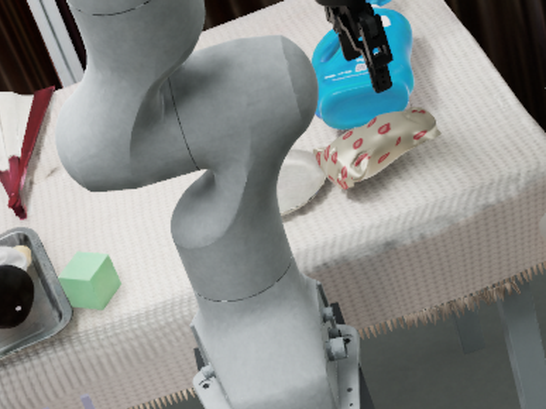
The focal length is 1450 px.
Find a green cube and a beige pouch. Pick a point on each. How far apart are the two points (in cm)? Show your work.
Green cube: at (93, 281), depth ≈ 177.4 cm
Beige pouch: at (357, 153), depth ≈ 176.2 cm
Gap across the image ≈ 35.6 cm
Depth gap = 177.4 - 176.2 = 1.2 cm
Straight-line distance = √(gap across the image² + depth gap²) = √(35.6² + 1.2²) = 35.6 cm
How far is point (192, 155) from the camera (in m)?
1.36
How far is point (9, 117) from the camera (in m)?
2.19
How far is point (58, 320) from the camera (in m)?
1.81
